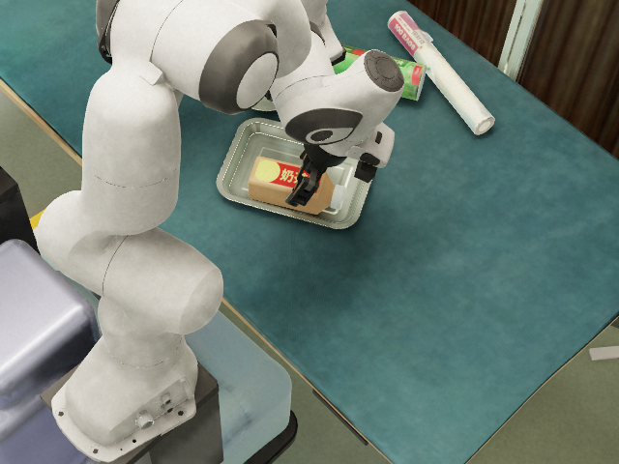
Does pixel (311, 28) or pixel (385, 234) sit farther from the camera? Pixel (385, 234)
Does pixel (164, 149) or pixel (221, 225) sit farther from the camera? Pixel (221, 225)
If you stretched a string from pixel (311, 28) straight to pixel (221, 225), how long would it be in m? ~0.41 metres
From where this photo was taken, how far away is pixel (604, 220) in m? ~1.90 metres
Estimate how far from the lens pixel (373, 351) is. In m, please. ~1.76 metres
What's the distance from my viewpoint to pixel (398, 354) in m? ~1.76 metres
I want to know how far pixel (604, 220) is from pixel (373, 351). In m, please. ~0.47 metres
